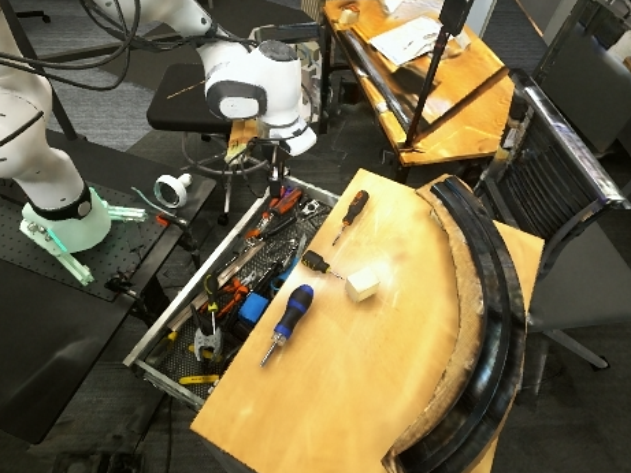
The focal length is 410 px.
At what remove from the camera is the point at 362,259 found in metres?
0.888

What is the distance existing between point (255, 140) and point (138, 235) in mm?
480

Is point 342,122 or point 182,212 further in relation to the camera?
point 342,122

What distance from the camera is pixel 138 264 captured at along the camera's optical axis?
0.993 m

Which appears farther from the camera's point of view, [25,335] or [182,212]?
[182,212]

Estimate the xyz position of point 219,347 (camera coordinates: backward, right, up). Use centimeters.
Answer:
(-83.3, -19.9, -23.1)

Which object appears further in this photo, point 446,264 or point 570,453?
point 570,453

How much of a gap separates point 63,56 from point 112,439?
1263mm

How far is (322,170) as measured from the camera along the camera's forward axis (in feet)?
7.535

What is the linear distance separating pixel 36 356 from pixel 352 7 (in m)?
1.756

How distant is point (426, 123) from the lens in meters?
1.435

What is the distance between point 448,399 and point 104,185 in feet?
3.420

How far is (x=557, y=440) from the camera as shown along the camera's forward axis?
1.536m

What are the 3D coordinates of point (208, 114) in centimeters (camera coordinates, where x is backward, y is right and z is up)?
(-170.6, -45.4, 51.8)

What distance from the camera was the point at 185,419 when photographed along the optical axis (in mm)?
1474

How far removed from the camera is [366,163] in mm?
2352

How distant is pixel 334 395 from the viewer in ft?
2.336
